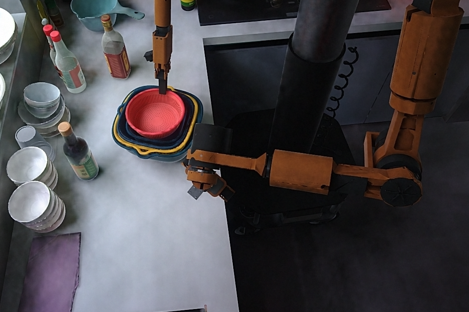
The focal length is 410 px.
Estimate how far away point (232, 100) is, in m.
1.889
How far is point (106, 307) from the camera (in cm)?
103.8
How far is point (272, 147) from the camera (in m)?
1.521
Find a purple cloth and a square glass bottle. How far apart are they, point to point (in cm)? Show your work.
Purple cloth: at (56, 292), depth ≈ 105.8 cm
Square glass bottle: at (113, 39), depth ≈ 131.5 cm
Gap across the image ≈ 72.3 cm
Depth gap = 131.5 - 105.8 = 25.7 cm
Straight-line distance = sqrt(gap across the image^2 + depth gap^2) = sqrt(72.3^2 + 25.7^2) = 76.7 cm
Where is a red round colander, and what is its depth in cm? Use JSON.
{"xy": [155, 119], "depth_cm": 125.4}
